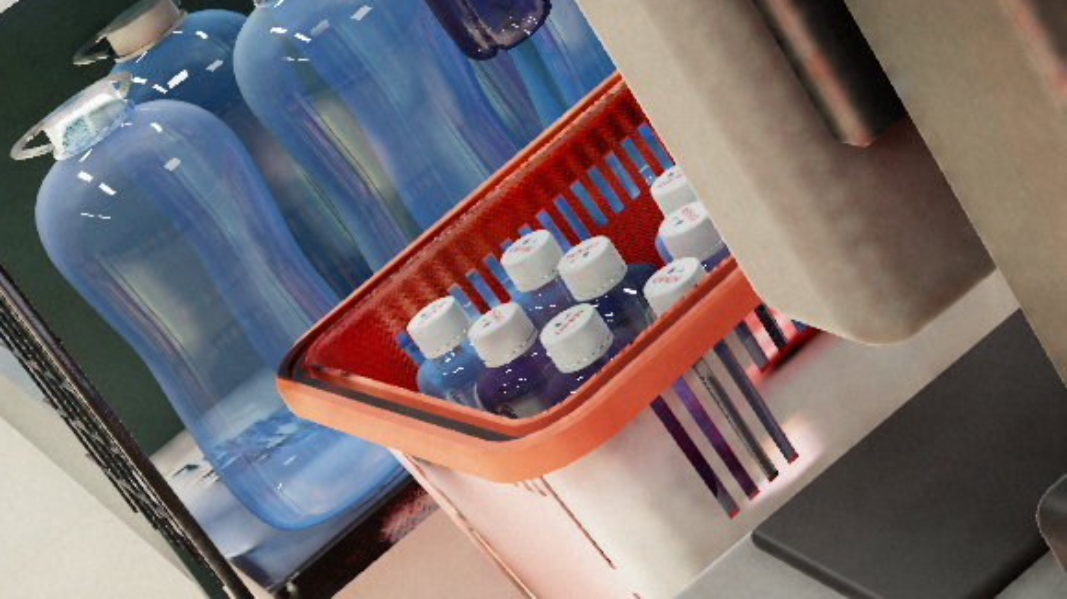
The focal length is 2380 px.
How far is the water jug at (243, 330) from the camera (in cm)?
139.5
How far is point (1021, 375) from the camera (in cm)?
101.3
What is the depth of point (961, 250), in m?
0.794
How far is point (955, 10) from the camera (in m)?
0.661
